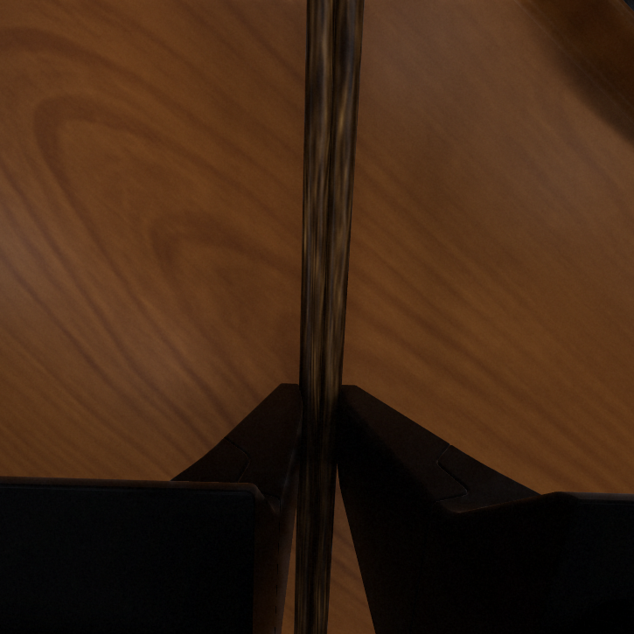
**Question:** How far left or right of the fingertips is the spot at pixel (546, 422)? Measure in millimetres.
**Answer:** 77 mm right

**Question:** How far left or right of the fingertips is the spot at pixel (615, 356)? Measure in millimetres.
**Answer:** 96 mm right

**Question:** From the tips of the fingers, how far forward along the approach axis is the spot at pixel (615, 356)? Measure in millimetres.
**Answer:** Around 47 mm

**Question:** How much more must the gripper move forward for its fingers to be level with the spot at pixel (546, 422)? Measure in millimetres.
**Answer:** Around 42 mm

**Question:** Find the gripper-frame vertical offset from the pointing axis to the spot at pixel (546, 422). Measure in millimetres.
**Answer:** 28 mm down

